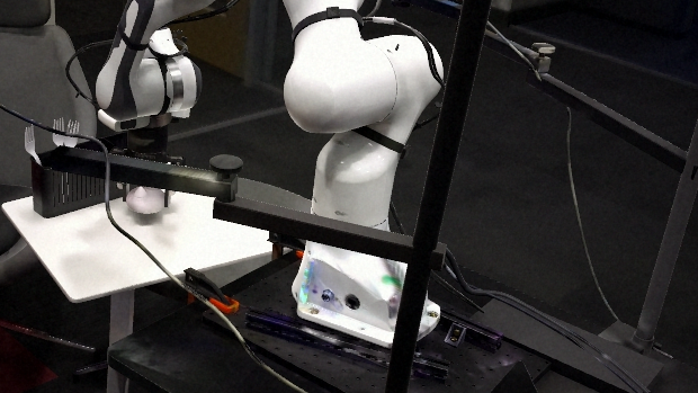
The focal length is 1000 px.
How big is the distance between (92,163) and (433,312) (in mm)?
580

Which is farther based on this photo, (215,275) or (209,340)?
(215,275)

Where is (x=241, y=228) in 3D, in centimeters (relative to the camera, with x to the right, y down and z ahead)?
(-20.9, 6.1, 194.1)

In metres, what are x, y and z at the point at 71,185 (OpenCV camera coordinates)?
(-0.531, -0.022, 1.899)

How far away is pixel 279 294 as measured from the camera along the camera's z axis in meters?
1.559

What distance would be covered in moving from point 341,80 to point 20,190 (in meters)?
1.526

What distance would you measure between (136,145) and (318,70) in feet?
2.216

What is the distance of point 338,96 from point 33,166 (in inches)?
33.47

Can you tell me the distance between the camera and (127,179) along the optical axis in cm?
110.6

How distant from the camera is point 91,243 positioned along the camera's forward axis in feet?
5.998

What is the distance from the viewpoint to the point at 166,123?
71.61 inches

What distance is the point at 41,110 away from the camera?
8.490ft

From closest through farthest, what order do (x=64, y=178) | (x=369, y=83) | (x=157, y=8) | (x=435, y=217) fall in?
(x=435, y=217), (x=369, y=83), (x=157, y=8), (x=64, y=178)

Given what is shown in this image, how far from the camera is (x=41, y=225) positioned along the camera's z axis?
1.868 meters

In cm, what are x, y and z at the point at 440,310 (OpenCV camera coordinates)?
(13.9, 17.3, 152.2)

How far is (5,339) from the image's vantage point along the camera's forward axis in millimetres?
2658

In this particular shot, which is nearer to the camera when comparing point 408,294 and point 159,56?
point 408,294

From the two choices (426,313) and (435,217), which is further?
(426,313)

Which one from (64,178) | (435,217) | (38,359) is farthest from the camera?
(38,359)

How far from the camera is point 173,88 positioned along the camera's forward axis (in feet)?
5.541

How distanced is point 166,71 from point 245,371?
56.5 centimetres

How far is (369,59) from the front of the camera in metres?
1.292

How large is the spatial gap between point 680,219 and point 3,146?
5.961 feet
